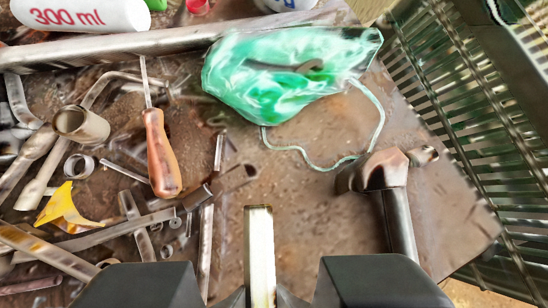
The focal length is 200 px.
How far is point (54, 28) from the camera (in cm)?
27.8
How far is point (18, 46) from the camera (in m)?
0.25
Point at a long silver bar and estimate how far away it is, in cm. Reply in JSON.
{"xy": [64, 52], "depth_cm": 25.2}
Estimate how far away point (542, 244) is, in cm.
40.2
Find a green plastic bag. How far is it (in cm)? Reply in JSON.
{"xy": [265, 84], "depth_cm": 23.7}
